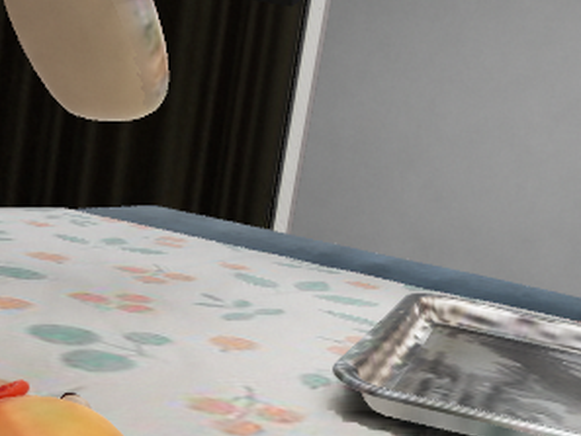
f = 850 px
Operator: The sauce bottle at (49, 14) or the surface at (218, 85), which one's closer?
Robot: The sauce bottle at (49, 14) sits closer.
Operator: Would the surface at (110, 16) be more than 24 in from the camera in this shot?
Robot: no
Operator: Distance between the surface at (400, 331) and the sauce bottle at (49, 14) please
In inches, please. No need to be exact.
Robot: Somewhere around 9 in.
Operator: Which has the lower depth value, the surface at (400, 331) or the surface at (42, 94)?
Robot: That's the surface at (400, 331).
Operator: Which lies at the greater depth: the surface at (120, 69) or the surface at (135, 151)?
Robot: That would be the surface at (135, 151).
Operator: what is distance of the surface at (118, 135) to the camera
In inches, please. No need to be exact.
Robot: Estimated at 44 in.
